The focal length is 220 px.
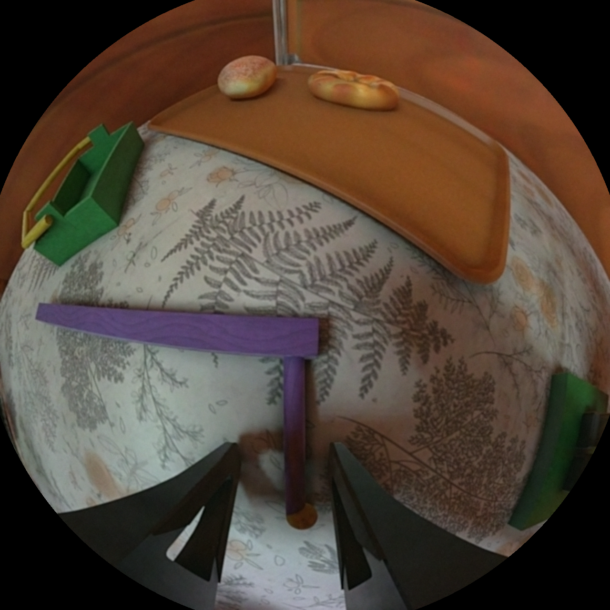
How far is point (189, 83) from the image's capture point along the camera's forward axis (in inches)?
8.67

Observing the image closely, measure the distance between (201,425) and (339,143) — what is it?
7.68 inches

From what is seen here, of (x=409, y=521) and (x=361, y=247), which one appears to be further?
(x=361, y=247)

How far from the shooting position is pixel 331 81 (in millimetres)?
142

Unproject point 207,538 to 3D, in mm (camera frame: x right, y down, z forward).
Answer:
(-33, 78, 40)

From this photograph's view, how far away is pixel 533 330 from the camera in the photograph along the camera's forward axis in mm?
93

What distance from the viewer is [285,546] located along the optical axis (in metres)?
0.06

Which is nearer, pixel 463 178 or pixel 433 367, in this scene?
pixel 433 367

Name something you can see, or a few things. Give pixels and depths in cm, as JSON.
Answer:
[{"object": "curved bread", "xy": [374, 99], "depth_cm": 14.5}, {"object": "brown tray", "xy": [379, 154], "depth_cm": 13.2}, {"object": "pole", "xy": [221, 339], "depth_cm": 7.9}, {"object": "basket", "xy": [73, 217], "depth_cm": 8.5}, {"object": "oval bread", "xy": [234, 81], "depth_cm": 13.8}]

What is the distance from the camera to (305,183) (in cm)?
12.3

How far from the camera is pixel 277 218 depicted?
11.4cm

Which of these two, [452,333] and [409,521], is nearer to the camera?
[409,521]

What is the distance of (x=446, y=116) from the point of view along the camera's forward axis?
17.2 cm

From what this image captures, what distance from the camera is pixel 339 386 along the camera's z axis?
8.7 centimetres

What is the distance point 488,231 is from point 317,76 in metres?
0.23

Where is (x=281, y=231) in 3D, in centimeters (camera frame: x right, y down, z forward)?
(-1.2, -3.8, 11.1)

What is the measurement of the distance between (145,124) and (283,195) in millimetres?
298
